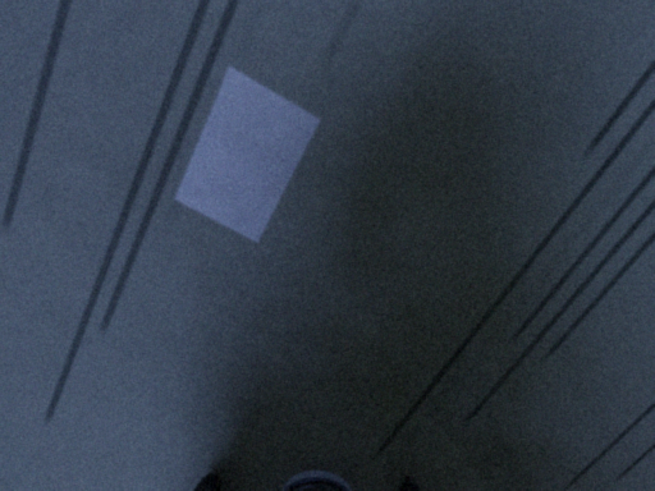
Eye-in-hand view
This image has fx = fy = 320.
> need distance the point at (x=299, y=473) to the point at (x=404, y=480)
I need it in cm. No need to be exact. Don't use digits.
Three centimetres
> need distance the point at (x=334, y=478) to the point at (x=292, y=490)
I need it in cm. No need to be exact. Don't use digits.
One centimetre
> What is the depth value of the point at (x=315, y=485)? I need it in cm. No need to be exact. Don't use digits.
Eight centimetres
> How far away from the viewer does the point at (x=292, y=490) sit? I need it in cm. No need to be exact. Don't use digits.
Eight centimetres
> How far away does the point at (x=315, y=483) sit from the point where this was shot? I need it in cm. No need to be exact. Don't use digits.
Eight centimetres
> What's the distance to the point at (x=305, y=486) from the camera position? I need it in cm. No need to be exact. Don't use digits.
Eight centimetres
